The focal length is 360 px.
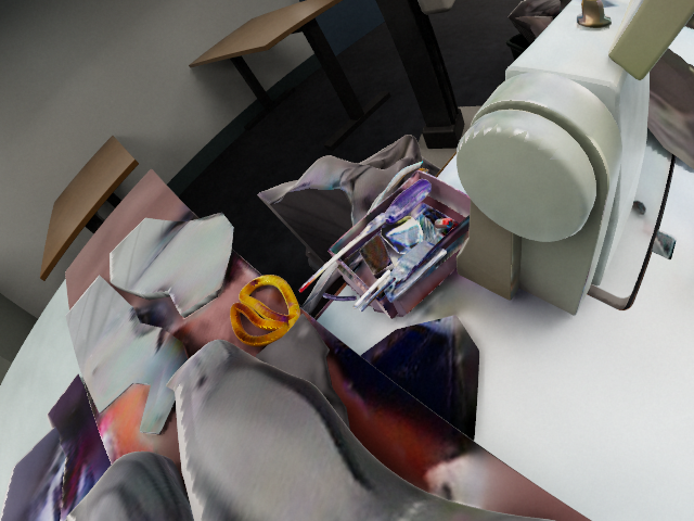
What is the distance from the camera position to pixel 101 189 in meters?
1.258

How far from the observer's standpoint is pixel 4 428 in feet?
2.258

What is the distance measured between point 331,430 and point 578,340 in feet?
0.754

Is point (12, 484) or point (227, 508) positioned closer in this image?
point (227, 508)

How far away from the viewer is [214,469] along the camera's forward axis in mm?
235

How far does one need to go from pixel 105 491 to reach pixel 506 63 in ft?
8.005

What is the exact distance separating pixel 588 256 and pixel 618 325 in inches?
4.35

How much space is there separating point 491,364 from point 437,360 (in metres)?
0.051

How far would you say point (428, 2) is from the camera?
0.808 meters

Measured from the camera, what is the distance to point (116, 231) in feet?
2.623

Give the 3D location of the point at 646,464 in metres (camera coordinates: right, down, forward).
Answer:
(0.242, 0.164, 0.184)

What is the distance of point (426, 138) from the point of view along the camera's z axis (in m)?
1.276

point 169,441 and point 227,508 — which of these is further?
point 169,441

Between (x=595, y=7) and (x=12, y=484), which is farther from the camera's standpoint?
(x=12, y=484)

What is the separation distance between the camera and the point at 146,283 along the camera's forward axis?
0.532 m

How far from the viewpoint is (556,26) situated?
19.9cm

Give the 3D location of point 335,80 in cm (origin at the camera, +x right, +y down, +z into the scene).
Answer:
(-6.2, -97.6, 178.3)
